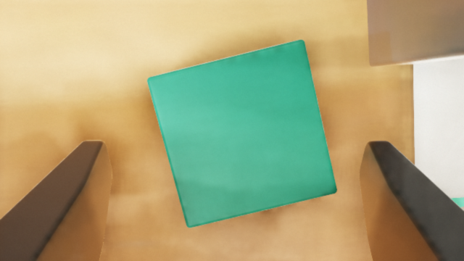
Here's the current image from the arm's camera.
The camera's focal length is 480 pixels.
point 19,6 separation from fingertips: 6.3 cm
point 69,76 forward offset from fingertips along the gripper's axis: 2.4 cm
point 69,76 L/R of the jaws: Left
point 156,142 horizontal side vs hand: Left
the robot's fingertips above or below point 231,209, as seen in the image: Above
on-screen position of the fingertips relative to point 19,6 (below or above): Below
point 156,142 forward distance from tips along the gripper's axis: 1.6 cm
